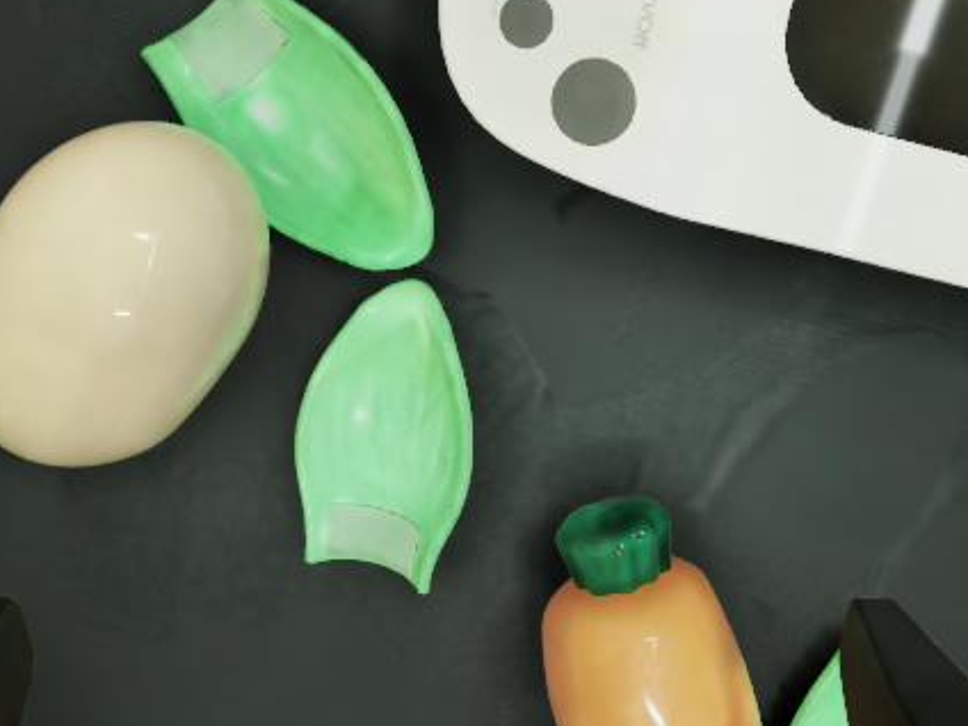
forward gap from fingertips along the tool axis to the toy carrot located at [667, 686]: 5.0 cm.
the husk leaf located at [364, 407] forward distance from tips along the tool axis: 9.4 cm.
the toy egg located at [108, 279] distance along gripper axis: 6.5 cm.
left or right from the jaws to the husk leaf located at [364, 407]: Left.
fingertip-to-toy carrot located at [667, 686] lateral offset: 3.3 cm right.
